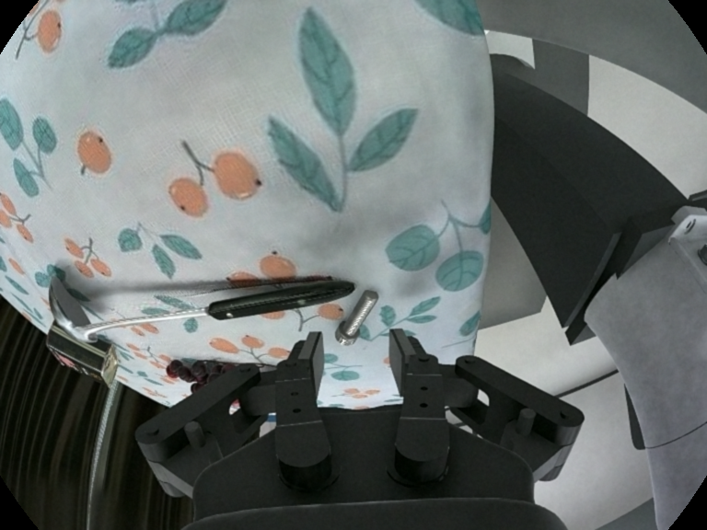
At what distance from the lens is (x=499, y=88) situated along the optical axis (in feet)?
1.175

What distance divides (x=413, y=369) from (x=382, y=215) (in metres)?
0.067

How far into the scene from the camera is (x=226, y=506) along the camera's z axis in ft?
0.131

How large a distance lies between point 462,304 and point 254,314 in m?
0.137

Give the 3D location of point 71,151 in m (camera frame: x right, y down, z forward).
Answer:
(-0.144, -0.058, 0.085)

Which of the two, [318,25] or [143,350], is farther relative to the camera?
[143,350]

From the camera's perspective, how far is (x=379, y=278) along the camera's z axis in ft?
0.521

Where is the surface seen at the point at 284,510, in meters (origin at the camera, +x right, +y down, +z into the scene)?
(-0.008, 0.028, 0.023)

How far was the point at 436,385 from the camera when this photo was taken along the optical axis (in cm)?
8.0

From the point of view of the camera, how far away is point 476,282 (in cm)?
16.9

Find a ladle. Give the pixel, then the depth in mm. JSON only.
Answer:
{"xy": [256, 305], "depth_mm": 154}

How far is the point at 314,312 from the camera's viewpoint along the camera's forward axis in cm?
18.6

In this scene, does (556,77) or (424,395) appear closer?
(424,395)

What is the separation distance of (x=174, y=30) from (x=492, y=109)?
12.3cm

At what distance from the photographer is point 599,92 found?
1.825 ft

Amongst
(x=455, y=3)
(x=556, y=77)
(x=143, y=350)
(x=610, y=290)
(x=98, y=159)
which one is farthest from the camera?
(x=556, y=77)

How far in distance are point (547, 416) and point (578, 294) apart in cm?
20.7

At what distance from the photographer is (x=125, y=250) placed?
0.454 feet
